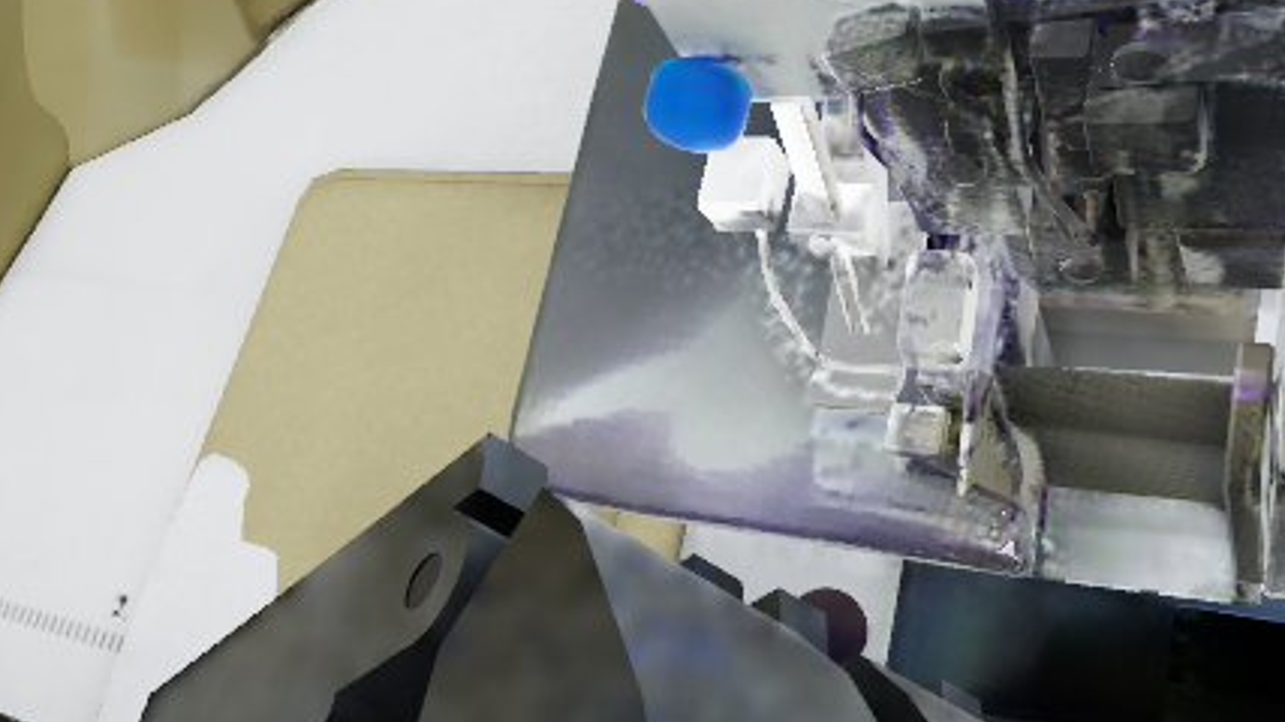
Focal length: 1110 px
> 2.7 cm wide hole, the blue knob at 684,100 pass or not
Yes
